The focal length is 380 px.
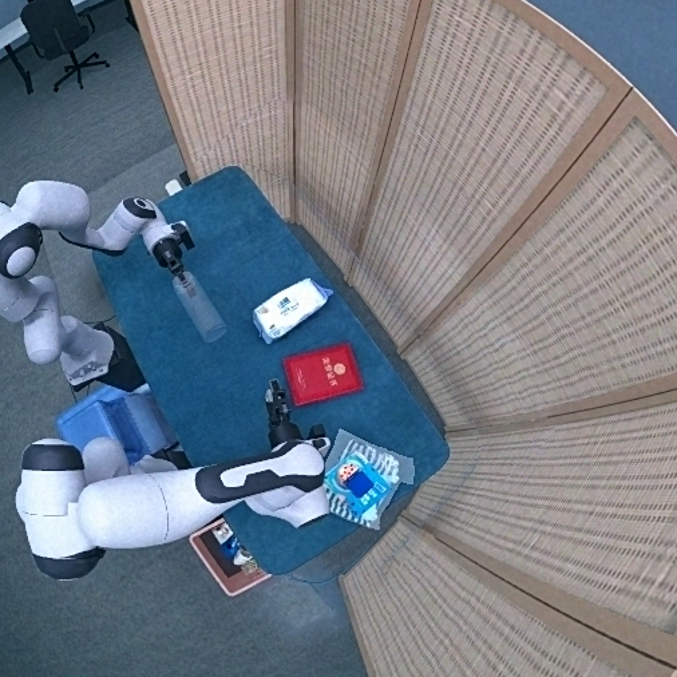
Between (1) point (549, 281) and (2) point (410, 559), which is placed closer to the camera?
(1) point (549, 281)

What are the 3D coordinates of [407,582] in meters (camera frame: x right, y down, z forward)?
(0.243, 0.799, 1.052)

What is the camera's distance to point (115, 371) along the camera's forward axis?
3.858ft

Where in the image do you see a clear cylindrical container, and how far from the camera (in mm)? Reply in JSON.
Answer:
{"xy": [196, 304], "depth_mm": 881}

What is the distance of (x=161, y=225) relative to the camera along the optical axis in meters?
0.93

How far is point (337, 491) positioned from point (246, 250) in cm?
85.5

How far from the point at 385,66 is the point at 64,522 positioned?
47.58 inches

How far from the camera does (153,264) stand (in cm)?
123.0

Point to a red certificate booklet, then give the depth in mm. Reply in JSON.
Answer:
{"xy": [337, 376], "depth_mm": 1175}

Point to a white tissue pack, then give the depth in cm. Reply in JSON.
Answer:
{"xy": [274, 311], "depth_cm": 112.5}

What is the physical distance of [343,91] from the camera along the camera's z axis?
1.05 meters

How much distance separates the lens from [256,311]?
1.13 metres

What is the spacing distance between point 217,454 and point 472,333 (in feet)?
3.07

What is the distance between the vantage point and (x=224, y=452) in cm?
108.3

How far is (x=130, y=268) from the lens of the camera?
1217mm

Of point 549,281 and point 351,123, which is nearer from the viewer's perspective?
point 549,281

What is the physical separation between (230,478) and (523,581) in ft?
1.86

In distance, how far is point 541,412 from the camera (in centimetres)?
108.4

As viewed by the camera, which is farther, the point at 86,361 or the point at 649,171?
the point at 86,361

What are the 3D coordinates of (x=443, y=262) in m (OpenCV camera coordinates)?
(0.350, -0.247, 1.201)
